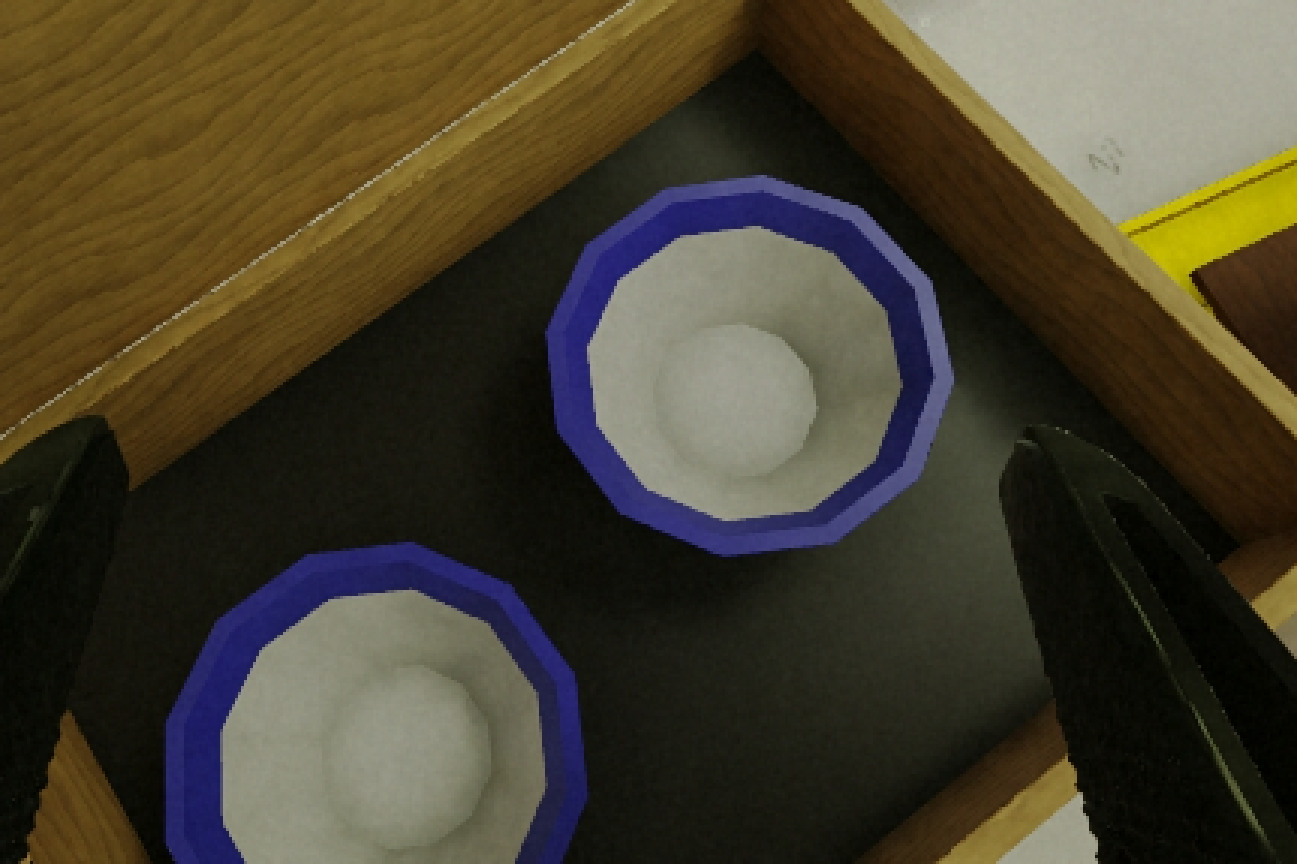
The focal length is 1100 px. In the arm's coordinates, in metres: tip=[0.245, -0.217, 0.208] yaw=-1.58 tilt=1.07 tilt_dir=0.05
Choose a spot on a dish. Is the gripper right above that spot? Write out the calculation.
Dish: pixel (708, 410)
Spot straight below the gripper: (606, 610)
Error right in the image ≈ 0.025 m
Error up in the image ≈ 0.045 m
Image right, in the arm's axes = (cos(yaw), sin(yaw)) = (cos(-1.58), sin(-1.58)) = (-0.009, -1.000)
Image up, in the arm's axes = (-sin(yaw), cos(yaw)) = (1.000, -0.009)
Move = error right × image right + error up × image up = 0.025 × (-0.009, -1.000) + 0.045 × (1.000, -0.009) = (0.045, -0.025) m
Goal = tip + move = (0.245, -0.217) + (0.045, -0.025) = (0.290, -0.242) m
Distance to move = √(0.045² + (-0.025)²) = 0.051 m
Lined up (within 0.02 m)? 0.051 ≥ 0.02, so no
